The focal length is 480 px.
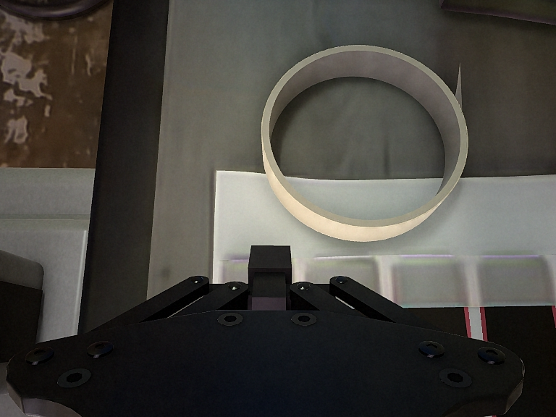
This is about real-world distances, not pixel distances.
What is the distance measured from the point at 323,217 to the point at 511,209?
0.278 ft

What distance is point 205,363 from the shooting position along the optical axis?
0.084 meters

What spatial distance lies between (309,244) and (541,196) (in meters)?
0.102

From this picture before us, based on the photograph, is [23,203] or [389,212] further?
[23,203]

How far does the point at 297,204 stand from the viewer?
0.188 meters

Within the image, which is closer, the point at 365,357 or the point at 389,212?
the point at 365,357

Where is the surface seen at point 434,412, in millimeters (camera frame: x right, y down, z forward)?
(23, 30, 72)

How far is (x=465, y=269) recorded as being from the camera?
7.73 inches

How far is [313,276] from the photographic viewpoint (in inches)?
7.70

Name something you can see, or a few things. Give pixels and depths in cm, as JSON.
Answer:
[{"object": "cream masking tape roll", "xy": [423, 87], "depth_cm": 21.3}]

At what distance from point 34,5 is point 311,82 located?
119.1cm

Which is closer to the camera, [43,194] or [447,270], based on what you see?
[447,270]

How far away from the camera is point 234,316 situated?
0.325ft

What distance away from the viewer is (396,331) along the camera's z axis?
0.308 ft

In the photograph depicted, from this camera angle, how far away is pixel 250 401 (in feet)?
0.244

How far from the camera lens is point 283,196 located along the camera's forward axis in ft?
0.641

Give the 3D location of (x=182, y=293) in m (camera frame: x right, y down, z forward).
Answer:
(-0.023, 0.020, 0.115)
